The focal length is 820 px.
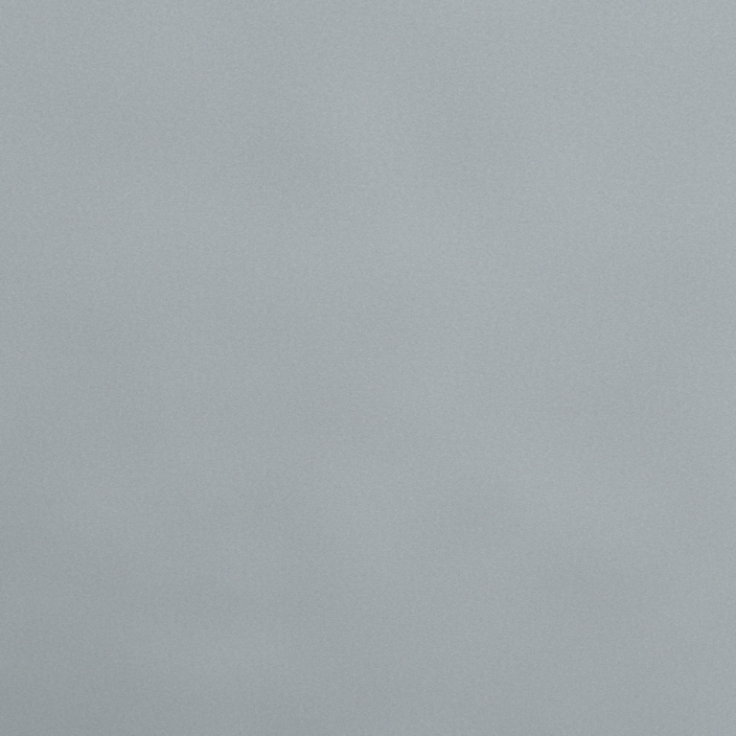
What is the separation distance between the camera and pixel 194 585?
94.7 centimetres

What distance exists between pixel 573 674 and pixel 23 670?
0.67m

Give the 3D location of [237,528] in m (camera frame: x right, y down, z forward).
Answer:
(-0.147, 0.180, 0.916)

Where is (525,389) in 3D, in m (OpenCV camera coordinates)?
(0.161, 0.022, 0.834)

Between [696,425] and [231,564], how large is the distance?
1.736 ft

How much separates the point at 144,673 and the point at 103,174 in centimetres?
59.9

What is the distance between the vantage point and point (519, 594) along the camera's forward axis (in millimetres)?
922

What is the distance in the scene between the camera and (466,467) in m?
0.87

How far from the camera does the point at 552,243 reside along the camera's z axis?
0.78 m

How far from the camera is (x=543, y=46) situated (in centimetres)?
71.9

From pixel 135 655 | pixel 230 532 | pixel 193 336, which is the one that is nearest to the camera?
pixel 193 336

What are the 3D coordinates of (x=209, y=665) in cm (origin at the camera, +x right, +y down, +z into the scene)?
(-19.2, 36.0, 98.7)

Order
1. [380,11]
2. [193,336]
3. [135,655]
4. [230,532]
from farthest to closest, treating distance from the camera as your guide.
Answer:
[135,655]
[230,532]
[193,336]
[380,11]

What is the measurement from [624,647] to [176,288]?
641mm

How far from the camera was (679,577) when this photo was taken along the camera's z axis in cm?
90.0

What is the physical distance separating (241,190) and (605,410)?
1.399 ft

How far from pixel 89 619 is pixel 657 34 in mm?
872

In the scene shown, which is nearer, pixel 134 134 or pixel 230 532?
pixel 134 134

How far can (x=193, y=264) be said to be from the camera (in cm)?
81.0

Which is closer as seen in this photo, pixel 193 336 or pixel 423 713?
pixel 193 336

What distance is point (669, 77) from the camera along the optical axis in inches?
28.37

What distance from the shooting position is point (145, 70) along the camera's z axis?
29.44 inches
